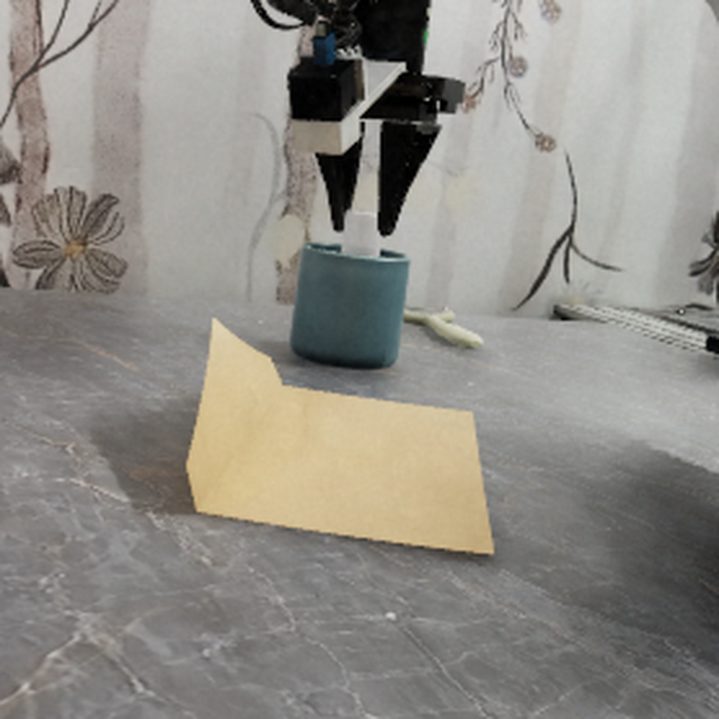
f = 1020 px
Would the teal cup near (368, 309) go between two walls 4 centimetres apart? No.
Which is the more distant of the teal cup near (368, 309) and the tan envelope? The teal cup.
